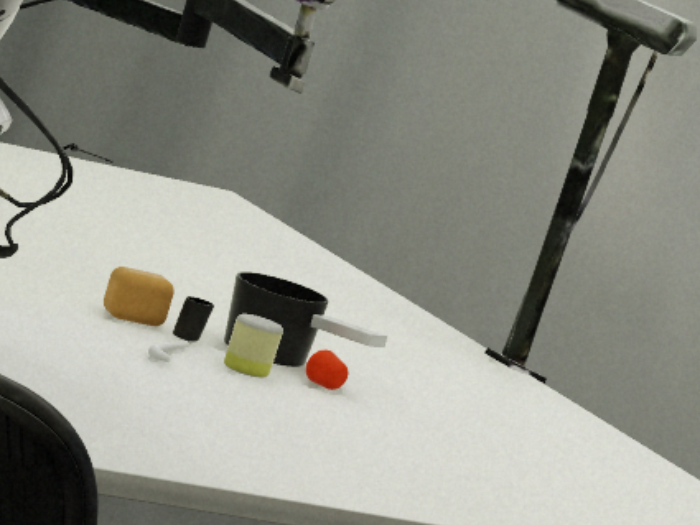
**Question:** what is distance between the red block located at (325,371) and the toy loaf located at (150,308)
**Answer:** about 19 centimeters

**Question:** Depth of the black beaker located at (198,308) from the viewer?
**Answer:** about 369 centimeters

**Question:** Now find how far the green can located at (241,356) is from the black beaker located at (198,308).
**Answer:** about 10 centimeters

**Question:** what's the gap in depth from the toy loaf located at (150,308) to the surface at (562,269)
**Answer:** about 149 centimeters

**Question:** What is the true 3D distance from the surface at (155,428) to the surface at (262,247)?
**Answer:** about 113 centimeters

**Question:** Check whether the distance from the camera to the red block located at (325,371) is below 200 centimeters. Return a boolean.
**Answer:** false

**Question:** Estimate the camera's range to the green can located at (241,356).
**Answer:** about 361 centimeters

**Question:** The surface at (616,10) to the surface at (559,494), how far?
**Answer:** about 72 centimeters

